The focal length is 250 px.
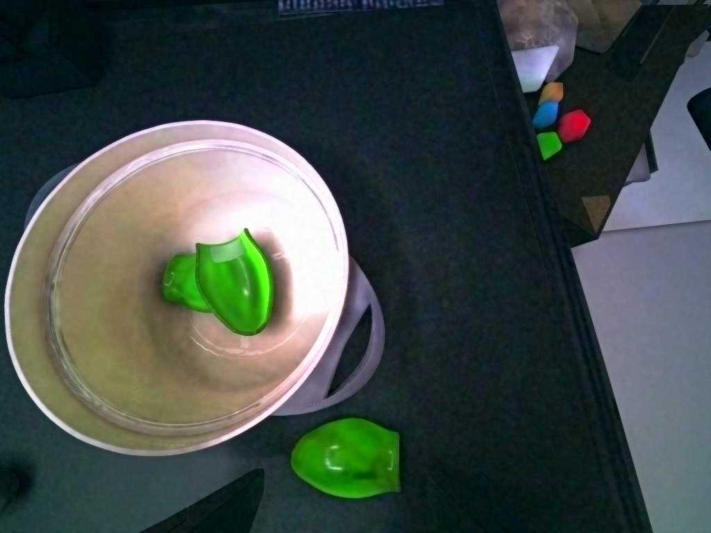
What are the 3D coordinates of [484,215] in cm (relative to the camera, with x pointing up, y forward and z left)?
(3.2, 15.4, -8.0)

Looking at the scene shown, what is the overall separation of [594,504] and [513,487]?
0.039 metres

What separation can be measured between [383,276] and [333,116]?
0.377ft

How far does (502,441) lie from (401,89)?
223 millimetres

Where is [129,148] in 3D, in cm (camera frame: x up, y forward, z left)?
(4.7, 9.8, 8.9)

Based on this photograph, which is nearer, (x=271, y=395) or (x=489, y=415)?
(x=271, y=395)

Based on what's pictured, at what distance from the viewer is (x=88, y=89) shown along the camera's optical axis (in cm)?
17.4

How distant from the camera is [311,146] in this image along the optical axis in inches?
6.48

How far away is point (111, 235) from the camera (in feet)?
0.364

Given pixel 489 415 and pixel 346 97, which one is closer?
pixel 489 415

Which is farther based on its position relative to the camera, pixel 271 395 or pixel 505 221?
pixel 505 221

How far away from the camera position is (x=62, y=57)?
6.10 inches

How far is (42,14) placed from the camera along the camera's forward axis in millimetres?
150

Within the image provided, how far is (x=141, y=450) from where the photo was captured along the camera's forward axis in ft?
0.240

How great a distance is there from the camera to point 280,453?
0.127 m

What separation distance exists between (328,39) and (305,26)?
0.070 ft

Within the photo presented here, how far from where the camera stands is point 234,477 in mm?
124
